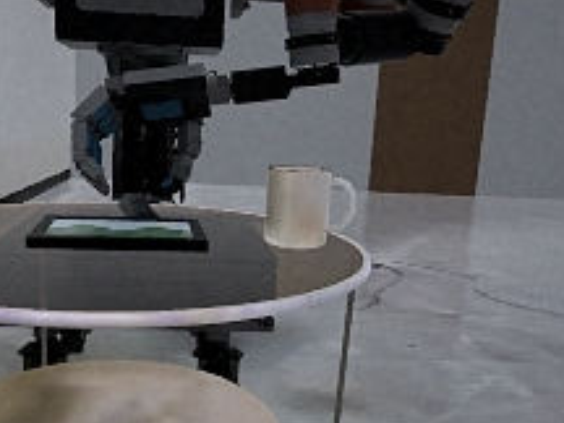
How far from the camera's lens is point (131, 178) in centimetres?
151.2

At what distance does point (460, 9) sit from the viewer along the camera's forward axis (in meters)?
1.033

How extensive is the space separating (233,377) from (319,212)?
22.86 inches

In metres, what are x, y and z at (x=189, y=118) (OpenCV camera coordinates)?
(-0.140, -0.137, 0.978)

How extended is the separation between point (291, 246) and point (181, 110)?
0.919ft

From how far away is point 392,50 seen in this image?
101.2cm

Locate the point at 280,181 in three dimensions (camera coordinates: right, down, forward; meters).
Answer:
(-0.004, -0.035, 0.791)

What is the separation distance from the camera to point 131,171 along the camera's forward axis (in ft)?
4.952

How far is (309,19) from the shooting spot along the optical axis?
905mm

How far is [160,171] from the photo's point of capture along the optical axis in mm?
1521

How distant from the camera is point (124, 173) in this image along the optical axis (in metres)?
1.507

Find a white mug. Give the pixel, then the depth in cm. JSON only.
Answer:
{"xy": [288, 202], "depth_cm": 78.9}

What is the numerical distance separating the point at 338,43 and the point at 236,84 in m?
0.150

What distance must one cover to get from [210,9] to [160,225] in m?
0.534

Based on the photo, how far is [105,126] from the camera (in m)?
0.932
